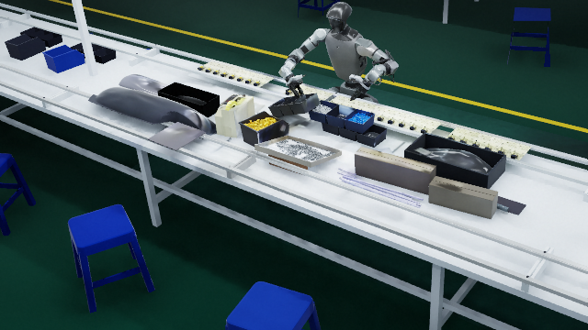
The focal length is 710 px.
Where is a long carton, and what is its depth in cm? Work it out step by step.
Location: (413, 174)
Opposite edges: (389, 184), (397, 155)
Span in pixels = sqrt((397 - 389)^2 + (184 - 155)^2) = 30 px
Actual span: about 14.1 cm
Depth = focal length * actual span / span in pixels = 710 * 14.1 / 30 = 333.7 cm
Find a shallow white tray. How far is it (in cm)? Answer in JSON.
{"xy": [272, 153], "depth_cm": 349.8}
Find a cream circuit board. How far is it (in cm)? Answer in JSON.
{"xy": [512, 153], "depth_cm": 338.0}
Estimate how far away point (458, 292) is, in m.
3.426
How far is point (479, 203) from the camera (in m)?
3.069
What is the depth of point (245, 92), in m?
4.314
